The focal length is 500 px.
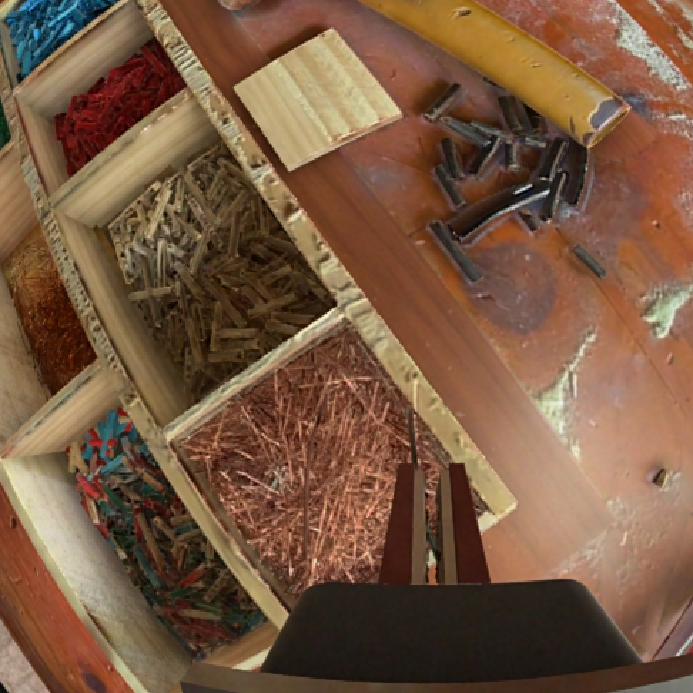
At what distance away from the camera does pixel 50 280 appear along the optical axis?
203mm

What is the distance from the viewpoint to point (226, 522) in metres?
0.135

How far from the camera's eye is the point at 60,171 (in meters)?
0.176

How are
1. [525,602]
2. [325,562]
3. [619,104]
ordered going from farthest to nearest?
1. [619,104]
2. [325,562]
3. [525,602]

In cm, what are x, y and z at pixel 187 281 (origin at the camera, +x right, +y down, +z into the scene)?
(-5.4, -2.1, 16.2)

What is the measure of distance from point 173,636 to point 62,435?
8.5 cm

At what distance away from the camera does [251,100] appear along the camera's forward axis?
206 millimetres

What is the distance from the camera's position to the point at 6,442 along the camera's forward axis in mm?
147

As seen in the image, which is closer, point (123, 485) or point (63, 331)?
point (123, 485)

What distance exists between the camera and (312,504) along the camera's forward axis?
0.134 m

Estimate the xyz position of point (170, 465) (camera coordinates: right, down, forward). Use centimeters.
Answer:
(-5.1, 3.4, 13.7)

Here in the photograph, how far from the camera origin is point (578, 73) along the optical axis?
16.5 centimetres

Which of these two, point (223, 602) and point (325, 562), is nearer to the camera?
point (325, 562)

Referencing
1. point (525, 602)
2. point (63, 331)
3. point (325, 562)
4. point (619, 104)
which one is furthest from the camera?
point (63, 331)

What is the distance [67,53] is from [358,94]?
12.9 cm

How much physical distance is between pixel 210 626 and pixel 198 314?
0.113 m

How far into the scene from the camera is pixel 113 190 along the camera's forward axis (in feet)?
0.546

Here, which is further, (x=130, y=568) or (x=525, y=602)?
(x=130, y=568)

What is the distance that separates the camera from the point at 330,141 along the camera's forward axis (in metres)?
0.199

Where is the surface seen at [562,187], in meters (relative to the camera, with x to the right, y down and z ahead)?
(0.086, -0.065, 0.183)

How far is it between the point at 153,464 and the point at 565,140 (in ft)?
0.697

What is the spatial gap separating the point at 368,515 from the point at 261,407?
1.60 inches
